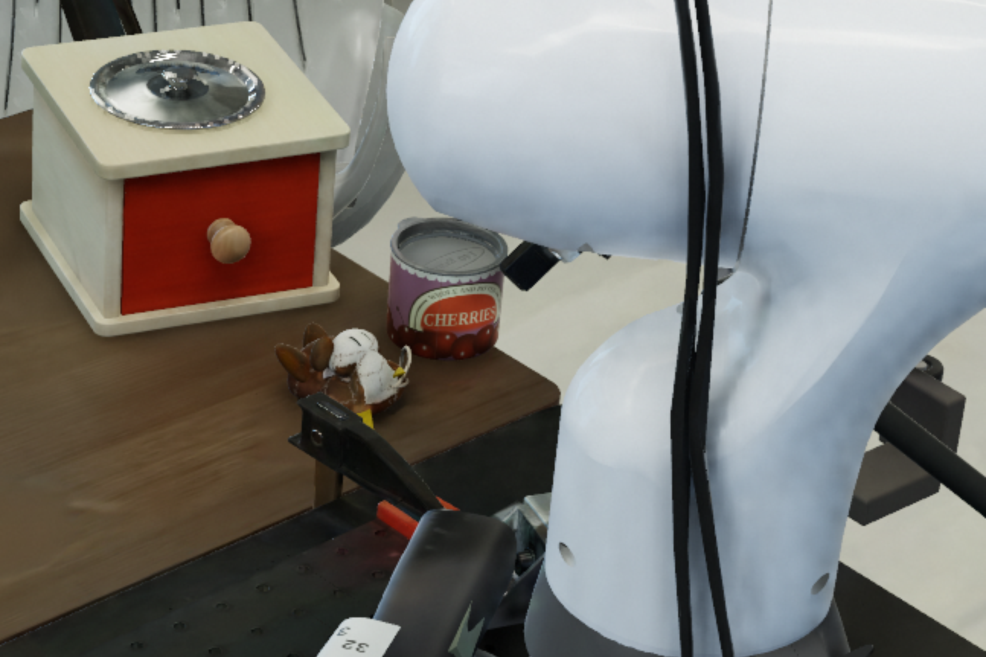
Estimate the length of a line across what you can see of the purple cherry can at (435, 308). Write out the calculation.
Actual size ≈ 6.3 cm
Edge pixels: (387, 302), (499, 318)
Size in the image = √((499 − 387)² + (318 − 302)²) = 113 px
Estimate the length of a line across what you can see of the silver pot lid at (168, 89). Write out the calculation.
Actual size ≈ 9.9 cm
Edge pixels: (89, 89), (265, 89)
Size in the image = 265 − 89 = 176 px
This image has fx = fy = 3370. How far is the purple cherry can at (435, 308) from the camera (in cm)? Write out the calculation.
Distance from the camera = focal length × actual size / size in the image = 3370 × 6.3 / 113 = 187.9 cm
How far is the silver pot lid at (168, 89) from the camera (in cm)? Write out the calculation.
Distance from the camera = focal length × actual size / size in the image = 3370 × 9.9 / 176 = 189.6 cm
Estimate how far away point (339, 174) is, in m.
2.478
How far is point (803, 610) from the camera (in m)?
1.244
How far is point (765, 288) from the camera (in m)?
1.184
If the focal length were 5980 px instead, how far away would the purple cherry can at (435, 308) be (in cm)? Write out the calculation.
Distance from the camera = focal length × actual size / size in the image = 5980 × 6.3 / 113 = 333.4 cm
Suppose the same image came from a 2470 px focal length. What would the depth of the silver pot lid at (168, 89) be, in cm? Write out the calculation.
Distance from the camera = focal length × actual size / size in the image = 2470 × 9.9 / 176 = 138.9 cm
